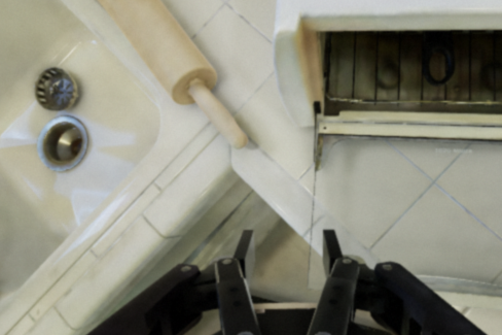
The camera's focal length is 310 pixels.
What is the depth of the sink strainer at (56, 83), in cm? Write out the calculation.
True size ≈ 8.6 cm
Edges: (56, 67), (56, 111)
Apparent size = 111 - 67 = 44 px
Distance from the camera = focal length * true size / apparent size = 310 * 8.6 / 44 = 60.6 cm
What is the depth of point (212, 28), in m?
0.39
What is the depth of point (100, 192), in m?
0.60
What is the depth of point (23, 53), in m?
0.59
